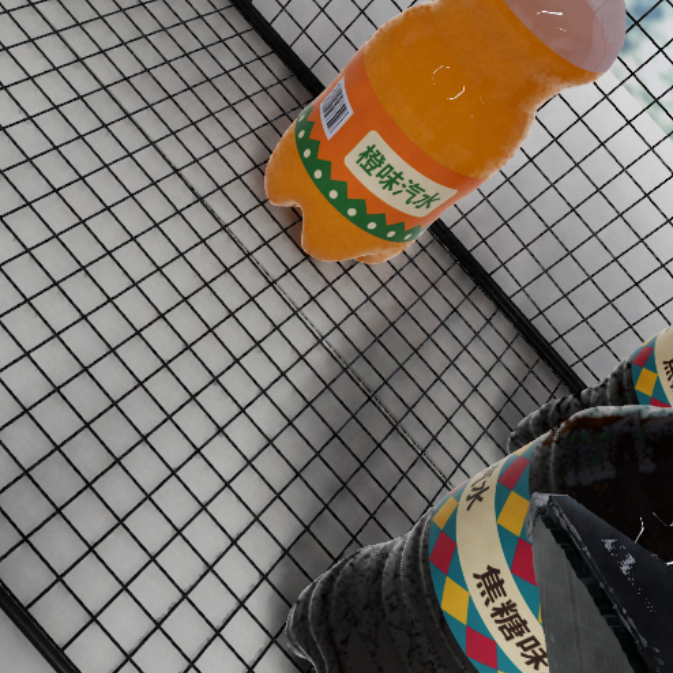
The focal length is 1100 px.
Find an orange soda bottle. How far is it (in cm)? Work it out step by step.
Position in the image: (503, 53)
Edge pixels: (393, 16), (520, 146)
Size in the image = sqrt((520 - 393)^2 + (146 - 16)^2) = 182 px
Real size: about 5.7 cm
Depth = focal length * real size / size in the image = 1100 * 5.7 / 182 = 34.5 cm
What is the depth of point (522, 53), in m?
0.315
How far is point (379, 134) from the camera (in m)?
0.344
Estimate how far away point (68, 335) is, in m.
0.307
